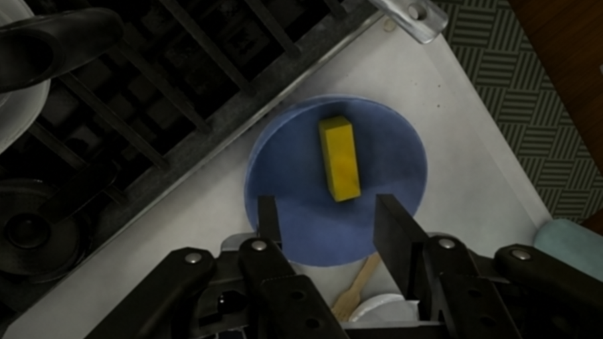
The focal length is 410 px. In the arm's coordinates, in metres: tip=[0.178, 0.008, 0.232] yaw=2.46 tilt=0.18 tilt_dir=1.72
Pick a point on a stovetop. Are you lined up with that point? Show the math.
Stovetop: at (228, 121)
Where the gripper would land: (252, 87)
Error right in the image ≈ -0.022 m
Error up in the image ≈ -0.030 m
Image right, in the arm's axes = (cos(yaw), sin(yaw)) = (cos(2.46), sin(2.46)) = (-0.777, 0.630)
Image up, in the arm's axes = (-sin(yaw), cos(yaw)) = (-0.630, -0.777)
Move = error right × image right + error up × image up = -0.022 × (-0.777, 0.630) + (-0.030) × (-0.630, -0.777) = (0.036, 0.009) m
New position = tip + move = (0.178, 0.008) + (0.036, 0.009) = (0.214, 0.017) m
Length of the move = √(0.036² + 0.009²) = 0.037 m
Lined up (within 0.02 m)? 0.037 ≥ 0.02, so no
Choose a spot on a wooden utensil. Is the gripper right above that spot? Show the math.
Wooden utensil: at (347, 309)
Where the gripper would land: (252, 87)
Error right in the image ≈ 0.124 m
Error up in the image ≈ -0.292 m
Image right, in the arm's axes = (cos(yaw), sin(yaw)) = (cos(2.46), sin(2.46)) = (-0.777, 0.630)
Image up, in the arm's axes = (-sin(yaw), cos(yaw)) = (-0.630, -0.777)
Move = error right × image right + error up × image up = 0.124 × (-0.777, 0.630) + (-0.292) × (-0.630, -0.777) = (0.088, 0.305) m
New position = tip + move = (0.178, 0.008) + (0.088, 0.305) = (0.266, 0.313) m
Length of the move = √(0.088² + 0.305²) = 0.317 m
Lined up (within 0.02 m)? 0.317 ≥ 0.02, so no
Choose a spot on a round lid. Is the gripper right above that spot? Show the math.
Round lid: at (14, 229)
Where the gripper would land: (252, 87)
Error right in the image ≈ -0.208 m
Error up in the image ≈ -0.117 m
Image right, in the arm's axes = (cos(yaw), sin(yaw)) = (cos(2.46), sin(2.46)) = (-0.777, 0.630)
Image up, in the arm's axes = (-sin(yaw), cos(yaw)) = (-0.630, -0.777)
Move = error right × image right + error up × image up = -0.208 × (-0.777, 0.630) + (-0.117) × (-0.630, -0.777) = (0.235, -0.040) m
New position = tip + move = (0.178, 0.008) + (0.235, -0.040) = (0.413, -0.032) m
Length of the move = √(0.235² + (-0.040)²) = 0.238 m
Lined up (within 0.02 m)? 0.238 ≥ 0.02, so no
